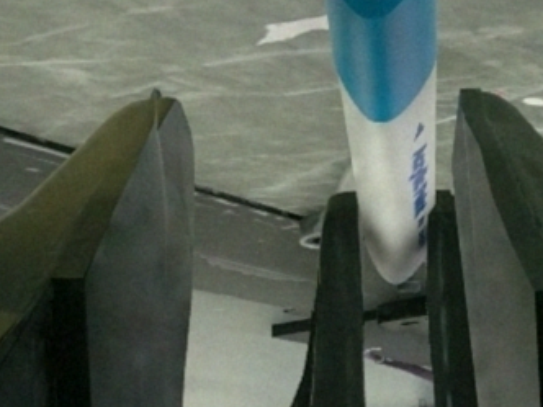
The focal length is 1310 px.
point [372, 267] further than 30 centimetres from cam
(Y/N)
Y
the blue marker cap seen at [386, 35] further than 5.6 centimetres from cam
(Y/N)
Y
point [460, 317] further than 10 centimetres from cam
(Y/N)
Y
point [403, 210] further than 10 centimetres from cam
(Y/N)
Y
